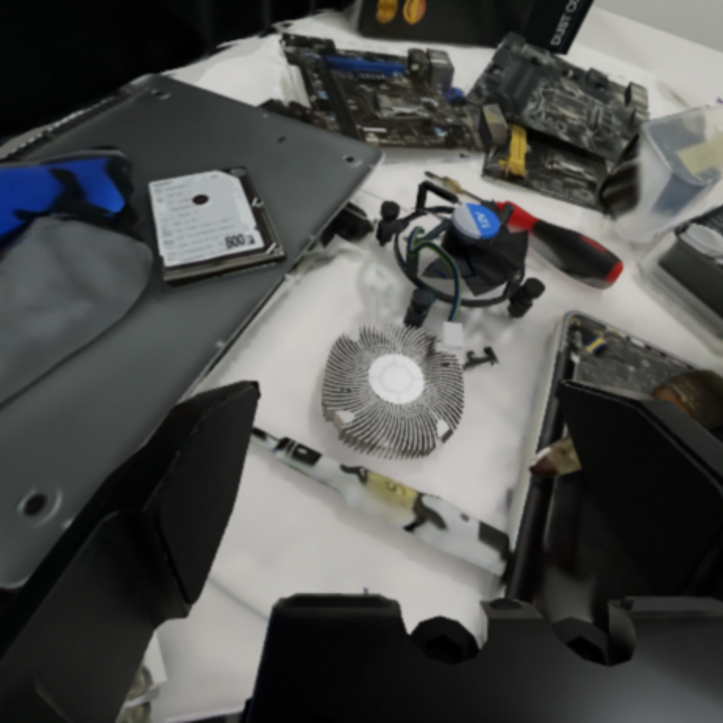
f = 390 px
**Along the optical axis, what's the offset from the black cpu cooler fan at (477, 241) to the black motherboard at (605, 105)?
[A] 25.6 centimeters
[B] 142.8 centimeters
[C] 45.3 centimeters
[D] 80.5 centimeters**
[A]

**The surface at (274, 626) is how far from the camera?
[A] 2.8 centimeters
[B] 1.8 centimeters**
[A]

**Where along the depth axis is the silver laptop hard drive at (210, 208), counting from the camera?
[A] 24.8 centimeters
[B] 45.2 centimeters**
[A]

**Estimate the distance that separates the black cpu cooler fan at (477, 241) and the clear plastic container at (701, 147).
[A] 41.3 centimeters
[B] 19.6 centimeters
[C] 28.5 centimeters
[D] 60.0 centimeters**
[C]

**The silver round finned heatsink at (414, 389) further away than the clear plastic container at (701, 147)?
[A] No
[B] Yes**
[A]

